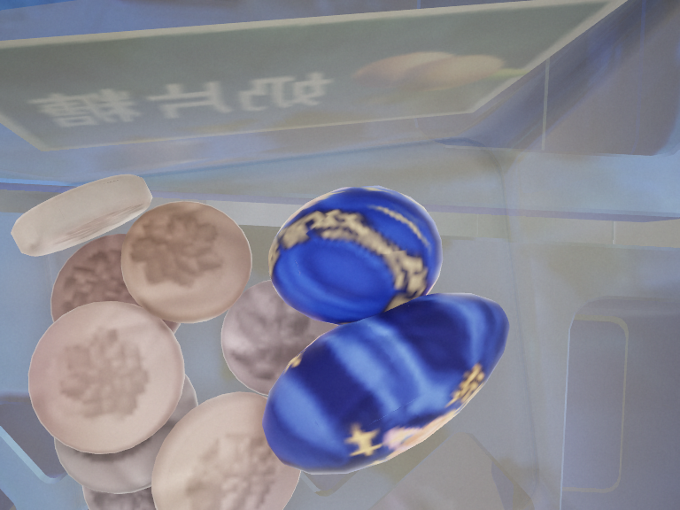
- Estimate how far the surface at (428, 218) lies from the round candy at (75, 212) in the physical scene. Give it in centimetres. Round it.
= 10
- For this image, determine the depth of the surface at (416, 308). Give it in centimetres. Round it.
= 16
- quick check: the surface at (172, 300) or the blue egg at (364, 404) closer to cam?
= blue egg at (364, 404)
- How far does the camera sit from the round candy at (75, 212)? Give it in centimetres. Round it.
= 16
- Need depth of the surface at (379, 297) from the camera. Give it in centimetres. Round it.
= 16
